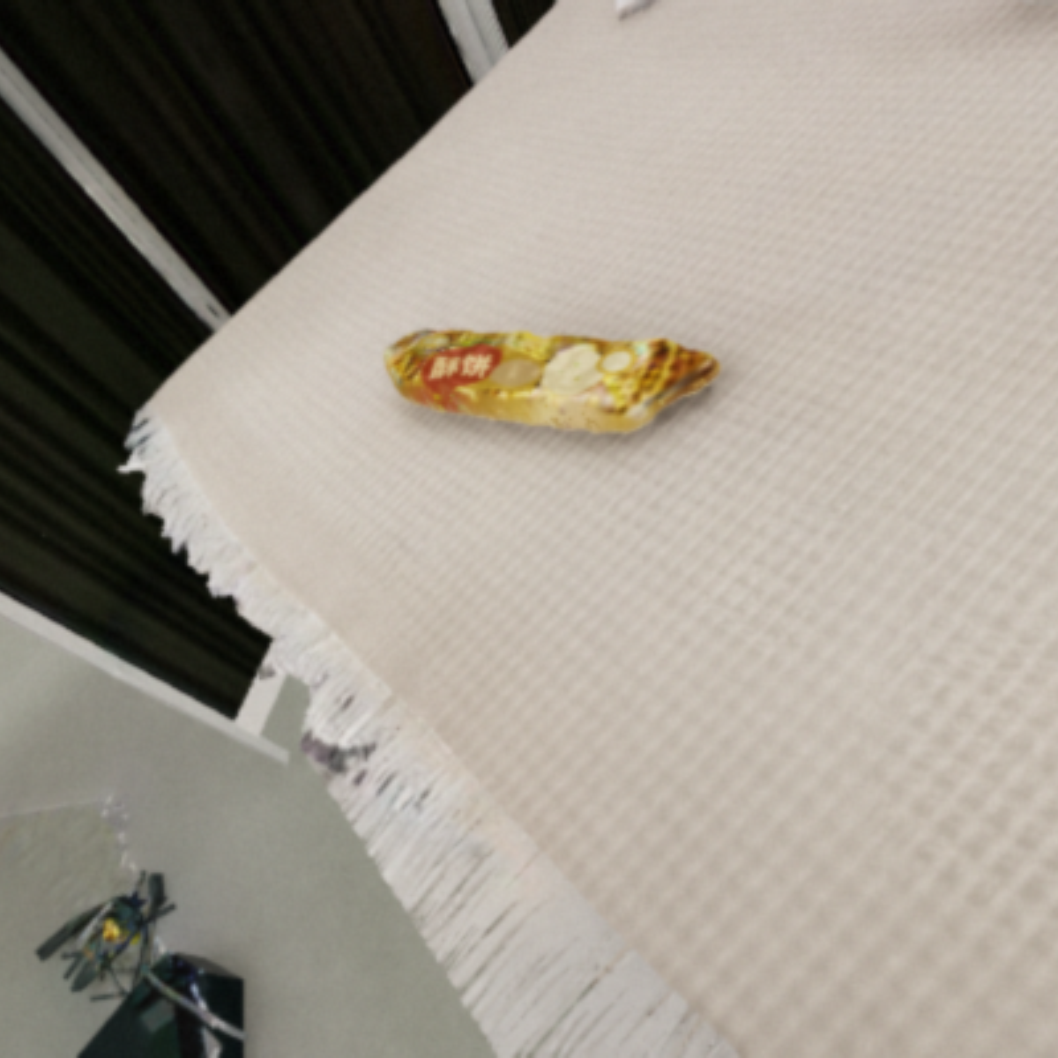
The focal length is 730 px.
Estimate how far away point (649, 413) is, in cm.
37.2
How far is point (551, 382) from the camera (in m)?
0.387
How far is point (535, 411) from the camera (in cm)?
40.1
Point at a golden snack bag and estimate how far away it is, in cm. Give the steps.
Pixel: (599, 379)
Endpoints: (549, 425), (554, 336)
Apparent size = sqrt((554 - 549)^2 + (425 - 336)^2) = 89 px
Physical size: about 4.9 cm
Depth = focal length * physical size / apparent size = 730 * 4.9 / 89 = 40.2 cm
